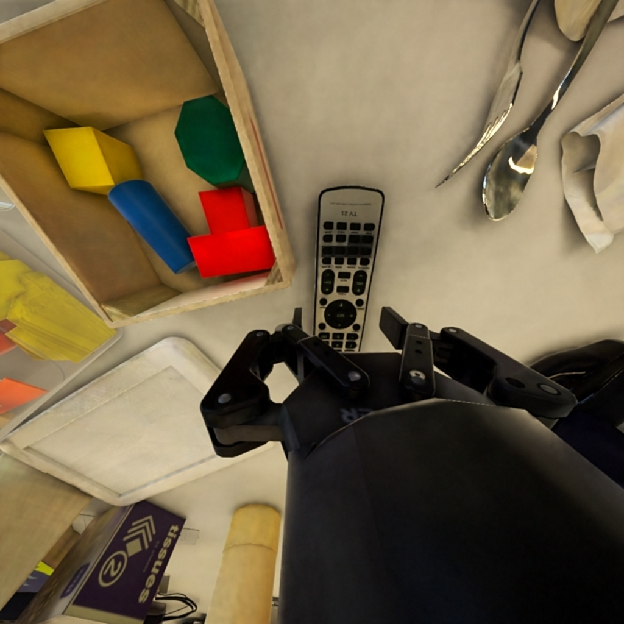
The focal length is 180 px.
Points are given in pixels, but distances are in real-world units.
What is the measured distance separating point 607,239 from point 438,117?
17.9 cm

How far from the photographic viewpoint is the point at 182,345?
194mm

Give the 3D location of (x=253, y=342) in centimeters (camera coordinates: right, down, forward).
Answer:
(-3.3, 1.7, 10.3)

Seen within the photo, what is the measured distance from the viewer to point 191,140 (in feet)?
0.340

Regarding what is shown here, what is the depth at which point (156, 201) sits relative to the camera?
0.131 meters

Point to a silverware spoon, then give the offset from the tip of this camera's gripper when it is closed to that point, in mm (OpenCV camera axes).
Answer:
(498,197), offset (122, -93, -26)

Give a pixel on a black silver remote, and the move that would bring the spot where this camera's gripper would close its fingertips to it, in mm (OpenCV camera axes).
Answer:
(353, 261), offset (8, -43, -23)

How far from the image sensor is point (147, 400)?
0.744 feet

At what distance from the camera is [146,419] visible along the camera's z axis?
24.0 cm

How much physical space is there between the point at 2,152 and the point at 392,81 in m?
0.231

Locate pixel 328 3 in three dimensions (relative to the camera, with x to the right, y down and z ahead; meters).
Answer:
(0.010, -0.189, 0.112)

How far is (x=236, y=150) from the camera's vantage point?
0.106 metres

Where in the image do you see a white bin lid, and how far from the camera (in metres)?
[124,423], 0.242 metres

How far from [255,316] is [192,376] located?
102 millimetres

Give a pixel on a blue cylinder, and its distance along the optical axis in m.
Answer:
(136, 199), 0.124 m

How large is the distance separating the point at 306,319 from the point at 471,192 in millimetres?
181

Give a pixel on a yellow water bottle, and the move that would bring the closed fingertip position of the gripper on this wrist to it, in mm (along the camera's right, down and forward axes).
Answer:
[232,604], offset (-135, 398, 78)

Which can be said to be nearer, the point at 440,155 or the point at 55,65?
the point at 55,65

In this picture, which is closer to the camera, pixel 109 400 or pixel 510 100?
pixel 510 100

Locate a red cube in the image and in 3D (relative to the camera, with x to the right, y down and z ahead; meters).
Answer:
(223, 209), at (-0.061, -0.070, 0.125)

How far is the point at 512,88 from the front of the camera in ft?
0.376

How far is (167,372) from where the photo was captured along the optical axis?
0.210 metres

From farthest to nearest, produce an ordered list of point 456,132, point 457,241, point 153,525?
point 153,525, point 457,241, point 456,132
